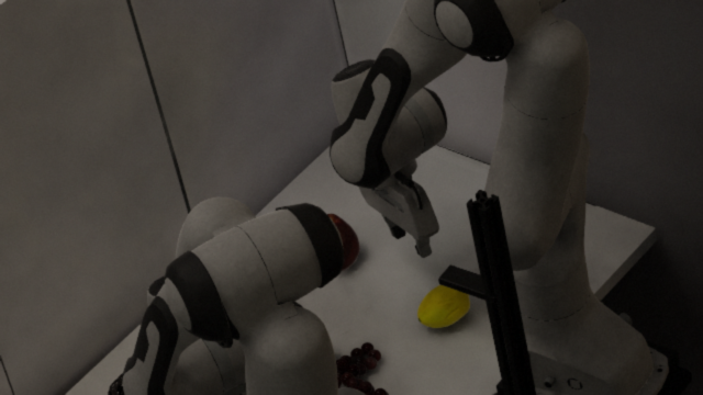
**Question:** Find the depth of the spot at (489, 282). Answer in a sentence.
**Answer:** The scene depth at the spot at (489, 282) is 11.3 ft.

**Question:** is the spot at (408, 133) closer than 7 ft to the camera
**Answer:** no

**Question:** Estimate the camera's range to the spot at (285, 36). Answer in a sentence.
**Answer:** The picture puts the spot at (285, 36) at a depth of 14.0 ft.

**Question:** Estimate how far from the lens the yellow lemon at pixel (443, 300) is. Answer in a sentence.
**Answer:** In camera coordinates, the yellow lemon at pixel (443, 300) has a depth of 13.3 ft.

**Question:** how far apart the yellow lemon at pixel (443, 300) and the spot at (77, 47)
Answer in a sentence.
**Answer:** A straight line from the yellow lemon at pixel (443, 300) to the spot at (77, 47) would be 2.2 ft long.

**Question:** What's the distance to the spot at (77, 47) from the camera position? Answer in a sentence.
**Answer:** Relative to the camera, the spot at (77, 47) sits at a depth of 12.8 ft.

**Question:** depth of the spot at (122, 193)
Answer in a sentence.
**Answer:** Measured from the camera, the spot at (122, 193) is 13.4 ft away.

